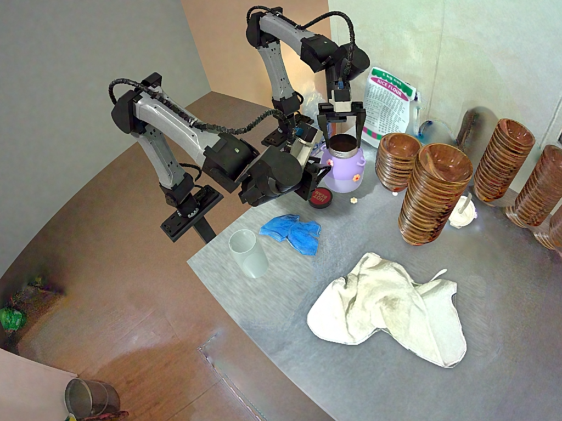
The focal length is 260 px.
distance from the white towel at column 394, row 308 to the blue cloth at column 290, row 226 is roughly 33.4 cm
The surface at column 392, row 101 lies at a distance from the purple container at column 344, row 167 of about 36.4 cm.
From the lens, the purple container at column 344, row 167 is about 56.8 cm away.
